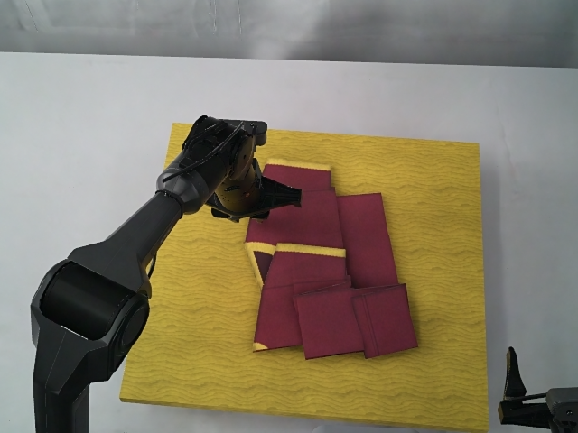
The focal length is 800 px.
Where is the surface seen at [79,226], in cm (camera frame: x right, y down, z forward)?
(-33.1, 1.6, 126.4)

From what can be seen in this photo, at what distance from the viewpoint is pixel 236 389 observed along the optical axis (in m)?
1.048

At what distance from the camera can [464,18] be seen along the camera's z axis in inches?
57.53

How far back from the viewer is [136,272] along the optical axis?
30.17 inches

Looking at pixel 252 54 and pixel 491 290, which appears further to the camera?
pixel 252 54

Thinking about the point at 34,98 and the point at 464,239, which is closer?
the point at 464,239

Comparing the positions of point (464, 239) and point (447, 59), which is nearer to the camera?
point (464, 239)

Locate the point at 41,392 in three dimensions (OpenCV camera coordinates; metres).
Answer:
(-0.236, 0.168, 0.760)

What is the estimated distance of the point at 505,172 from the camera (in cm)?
130.9

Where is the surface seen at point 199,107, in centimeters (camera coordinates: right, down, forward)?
(-15.5, -18.8, 137.8)

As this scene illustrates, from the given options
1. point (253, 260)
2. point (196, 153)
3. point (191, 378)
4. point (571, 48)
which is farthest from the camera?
point (571, 48)

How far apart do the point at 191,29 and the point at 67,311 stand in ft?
2.911

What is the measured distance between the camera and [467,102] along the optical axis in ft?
4.528

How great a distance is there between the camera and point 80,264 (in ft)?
2.519

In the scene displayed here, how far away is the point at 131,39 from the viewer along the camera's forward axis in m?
1.549

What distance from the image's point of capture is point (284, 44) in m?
1.505

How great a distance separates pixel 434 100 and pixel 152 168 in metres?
0.497

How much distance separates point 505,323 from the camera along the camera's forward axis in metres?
1.180

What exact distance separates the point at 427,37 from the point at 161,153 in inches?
21.98

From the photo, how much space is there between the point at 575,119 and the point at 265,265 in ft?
2.018

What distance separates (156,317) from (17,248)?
29.7 cm

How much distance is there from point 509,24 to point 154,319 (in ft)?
2.802

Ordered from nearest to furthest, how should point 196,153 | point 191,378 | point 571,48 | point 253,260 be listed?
point 196,153 → point 191,378 → point 253,260 → point 571,48
